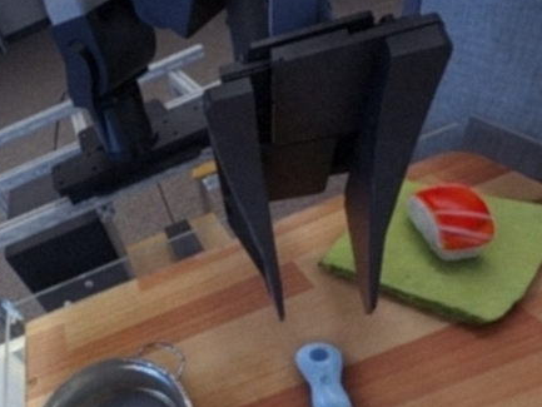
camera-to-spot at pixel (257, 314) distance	26.0cm
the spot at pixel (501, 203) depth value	32.0cm
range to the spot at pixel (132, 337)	24.6cm
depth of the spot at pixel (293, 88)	18.9cm
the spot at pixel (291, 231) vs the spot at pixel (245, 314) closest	The spot at pixel (245, 314)
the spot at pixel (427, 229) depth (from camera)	29.0cm
